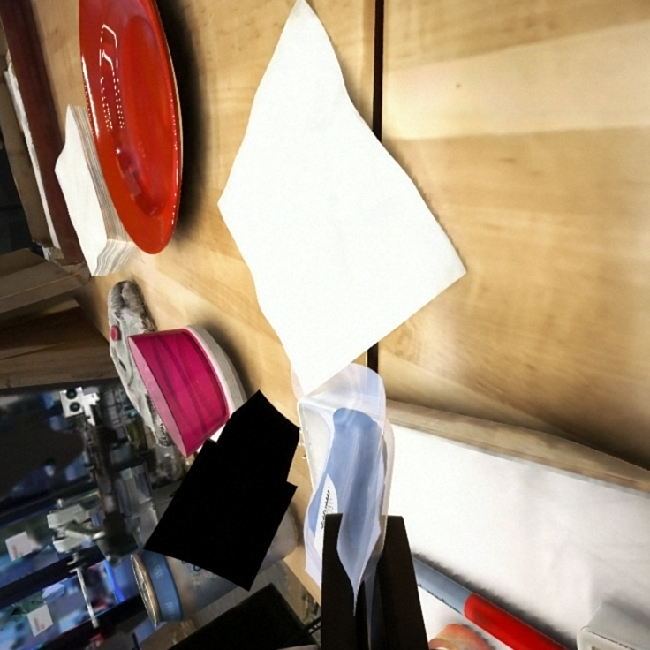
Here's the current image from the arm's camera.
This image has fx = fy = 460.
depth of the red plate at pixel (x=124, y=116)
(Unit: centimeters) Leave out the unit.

48.7

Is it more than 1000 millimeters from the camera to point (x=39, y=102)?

No

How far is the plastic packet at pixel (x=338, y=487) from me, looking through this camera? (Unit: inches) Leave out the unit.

5.0

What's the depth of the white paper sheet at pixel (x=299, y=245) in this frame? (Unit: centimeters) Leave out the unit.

27.9

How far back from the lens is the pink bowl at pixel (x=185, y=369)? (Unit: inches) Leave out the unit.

14.5

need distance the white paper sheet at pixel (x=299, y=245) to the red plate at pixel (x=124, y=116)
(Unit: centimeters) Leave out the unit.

33.5

